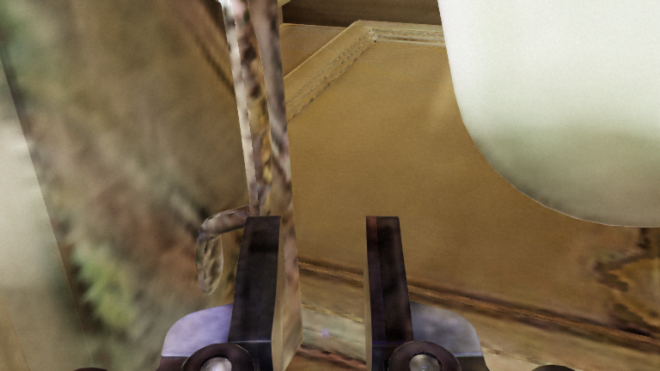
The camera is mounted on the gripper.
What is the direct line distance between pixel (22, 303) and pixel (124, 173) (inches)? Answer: 1.4
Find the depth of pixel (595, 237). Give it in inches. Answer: 16.2
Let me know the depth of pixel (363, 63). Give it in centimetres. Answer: 72.6
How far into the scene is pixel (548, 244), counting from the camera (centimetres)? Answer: 40.8
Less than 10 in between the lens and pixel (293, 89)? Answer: No.
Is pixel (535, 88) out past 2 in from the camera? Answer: Yes.
